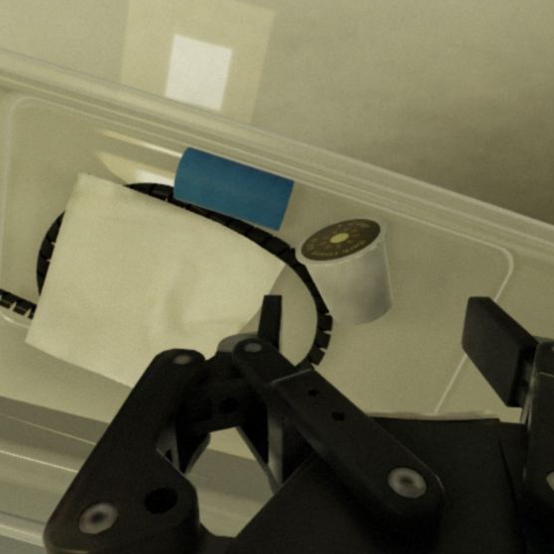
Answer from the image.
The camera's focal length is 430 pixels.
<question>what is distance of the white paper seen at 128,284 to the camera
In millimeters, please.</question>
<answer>258 mm</answer>
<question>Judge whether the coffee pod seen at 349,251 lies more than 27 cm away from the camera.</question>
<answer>no</answer>
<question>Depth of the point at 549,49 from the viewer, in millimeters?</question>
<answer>216 mm</answer>
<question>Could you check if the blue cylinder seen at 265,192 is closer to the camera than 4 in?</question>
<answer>no</answer>
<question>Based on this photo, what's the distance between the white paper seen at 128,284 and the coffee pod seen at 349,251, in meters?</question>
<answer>0.14 m</answer>
